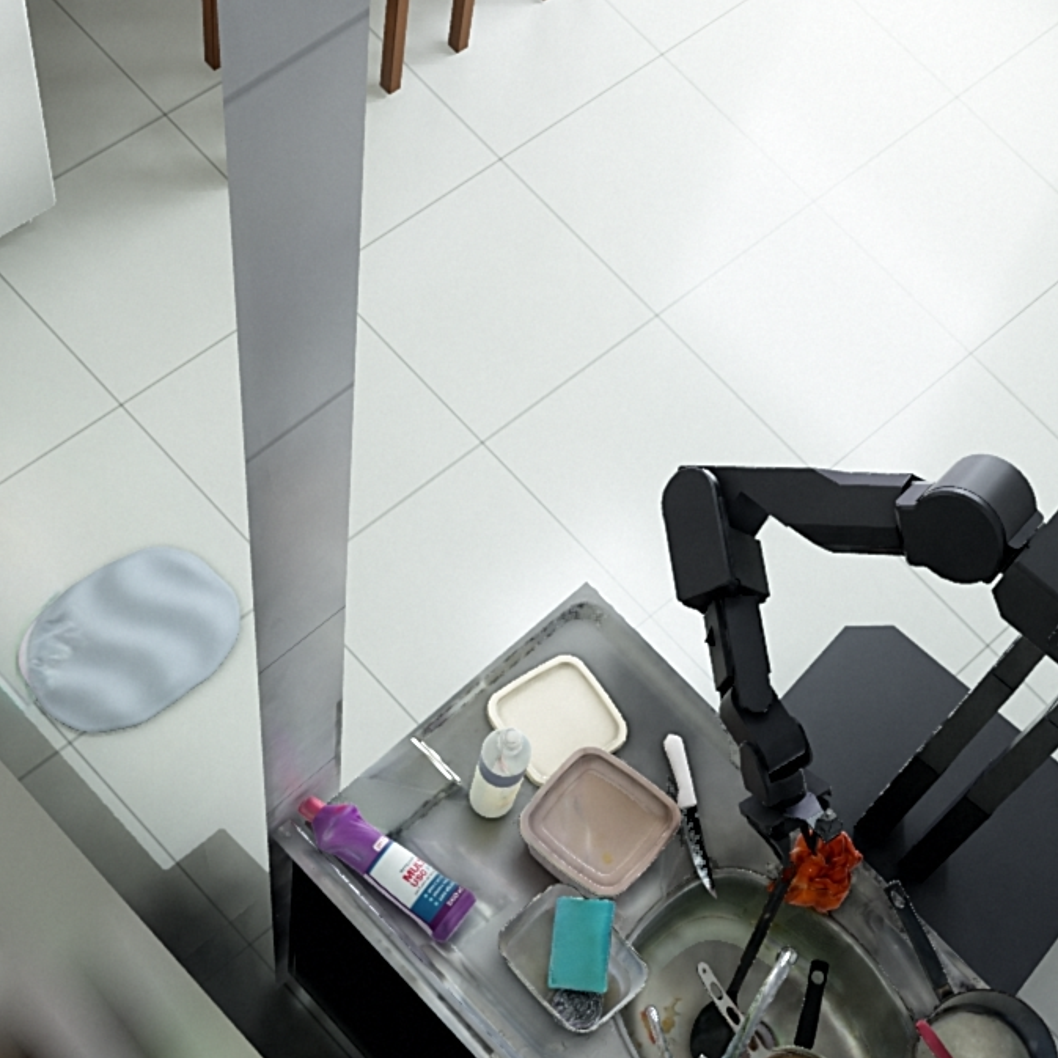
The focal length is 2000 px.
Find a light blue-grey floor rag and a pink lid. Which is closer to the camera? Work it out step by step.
Light blue-grey floor rag: at (112, 683), depth ≈ 334.9 cm
Pink lid: at (588, 841), depth ≈ 248.7 cm
Depths: 248.7 < 334.9
Closer: pink lid
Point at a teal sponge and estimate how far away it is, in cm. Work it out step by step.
Position in the image: (591, 955)
Opposite edges: (576, 990), (586, 899)
Size in pixels = √((586 − 576)² + (990 − 899)²) = 92 px
Physical size ≈ 11.0 cm
Depth = focal length × physical size ÷ size in pixels = 2000 × 11.0 ÷ 92 = 239.1 cm
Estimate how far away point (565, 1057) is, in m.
2.454
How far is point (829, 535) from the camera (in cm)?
237.8
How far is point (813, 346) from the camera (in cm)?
396.6
